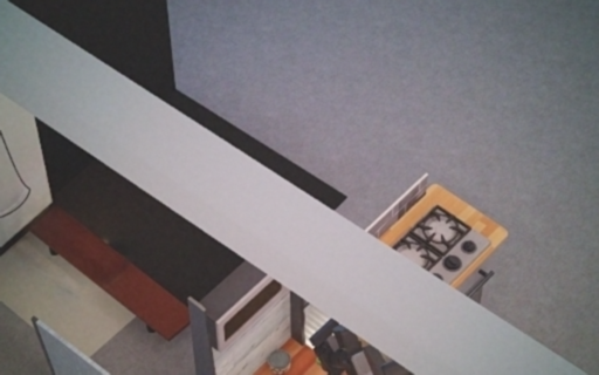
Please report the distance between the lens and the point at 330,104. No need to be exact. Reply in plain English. Roughly 5.5m from the viewpoint.
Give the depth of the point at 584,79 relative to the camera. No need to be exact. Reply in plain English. The camera is 5.6m from the point at 584,79.
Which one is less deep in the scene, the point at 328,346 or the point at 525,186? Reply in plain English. The closer one is the point at 328,346.
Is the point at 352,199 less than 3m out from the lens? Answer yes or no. No.
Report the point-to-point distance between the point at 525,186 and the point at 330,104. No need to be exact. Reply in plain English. Close to 0.8m.
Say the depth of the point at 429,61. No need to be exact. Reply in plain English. Roughly 5.7m.
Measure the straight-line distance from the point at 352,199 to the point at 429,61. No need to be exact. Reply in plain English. Roughly 0.7m.
